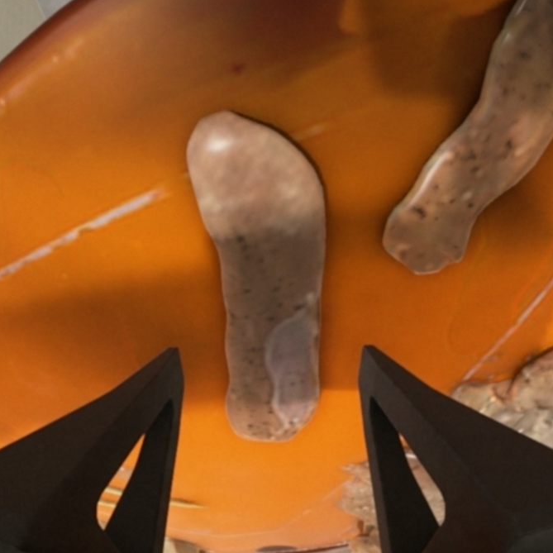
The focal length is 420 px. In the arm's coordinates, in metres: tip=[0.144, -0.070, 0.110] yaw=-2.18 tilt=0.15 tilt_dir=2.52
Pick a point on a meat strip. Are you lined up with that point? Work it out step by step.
Meat strip: pixel (276, 378)
Going straight down, the gripper lands at: (270, 337)
Gap right in the image ≈ 0.002 m
Gap up in the image ≈ -0.020 m
Image right, in the arm's axes = (cos(yaw), sin(yaw)) = (cos(-2.18), sin(-2.18)) = (-0.572, -0.820)
Image up, in the arm's axes = (-sin(yaw), cos(yaw)) = (0.820, -0.572)
Move = gap right × image right + gap up × image up = 0.002 × (-0.572, -0.820) + (-0.020) × (0.820, -0.572) = (-0.018, 0.010) m
Target = tip + move = (0.144, -0.070) + (-0.018, 0.010) = (0.126, -0.060) m
Length of the move = √((-0.018)² + 0.010²) = 0.021 m
Lined up (within 0.02 m)? 0.021 ≥ 0.02, so no
